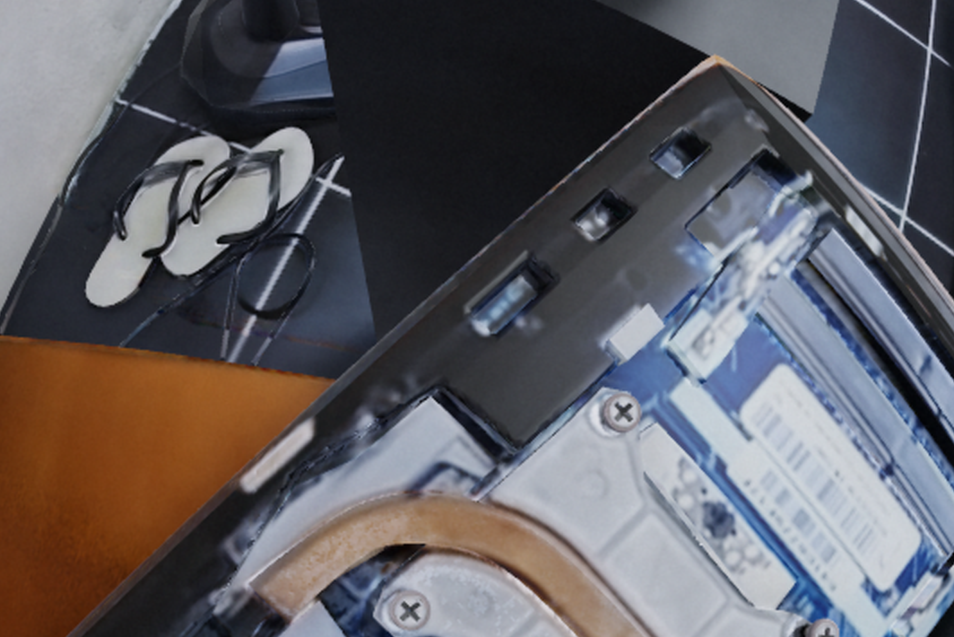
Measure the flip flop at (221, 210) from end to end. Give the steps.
Physical size ≈ 23.4 cm
Opposite edges: (172, 243), (313, 152)
Size in pixels = √((313 - 172)² + (243 - 152)²) = 168 px
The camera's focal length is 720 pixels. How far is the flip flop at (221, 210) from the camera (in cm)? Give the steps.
Depth = focal length × physical size / size in pixels = 720 × 23.4 / 168 = 100.3 cm
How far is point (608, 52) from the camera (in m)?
0.165
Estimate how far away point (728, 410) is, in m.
0.118
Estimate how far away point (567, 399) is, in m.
0.108
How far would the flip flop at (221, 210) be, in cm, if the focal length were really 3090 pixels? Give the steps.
Depth = focal length × physical size / size in pixels = 3090 × 23.4 / 168 = 430.4 cm
